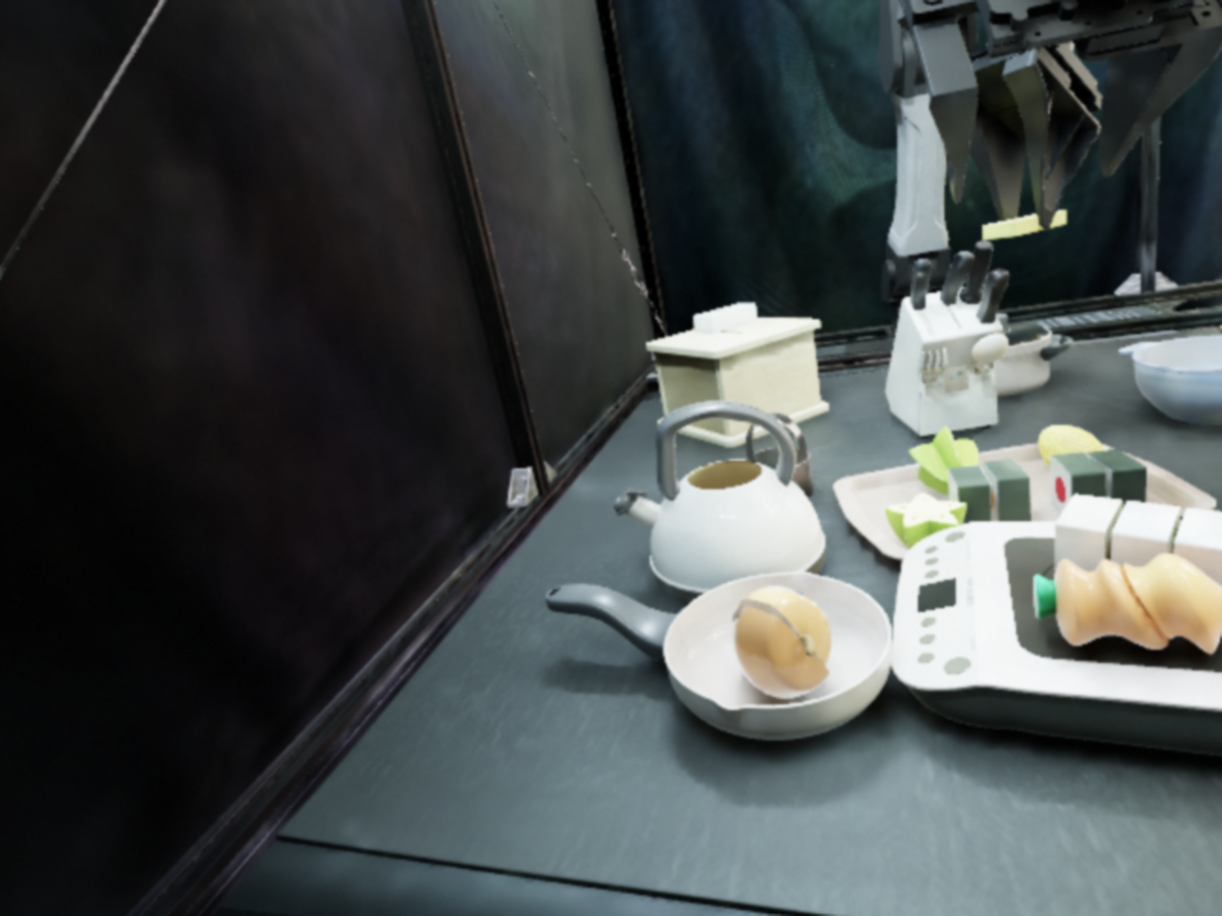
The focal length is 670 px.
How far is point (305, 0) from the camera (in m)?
0.433
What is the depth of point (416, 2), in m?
0.526
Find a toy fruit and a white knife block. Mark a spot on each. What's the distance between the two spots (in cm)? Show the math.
Toy fruit: at (756, 643), depth ≈ 32.8 cm
White knife block: at (905, 391), depth ≈ 67.2 cm
Difference across the image ≈ 25.0 cm
Depth difference = 67.2 − 32.8 = 34.4 cm
Distance = √(difference across the image² + depth difference²) = √(25.0² + 34.4²) = 42.5 cm
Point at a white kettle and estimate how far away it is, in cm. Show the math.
Position in the image: (771, 520)
Opposite edges: (643, 524), (792, 476)
Span in the image = √((792 − 643)² + (524 − 476)²) = 157 px
True span ≈ 11.0 cm
Distance from the camera = focal length × true span / span in the image = 670 × 11.0 / 157 = 46.9 cm
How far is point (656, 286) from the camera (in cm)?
116.3
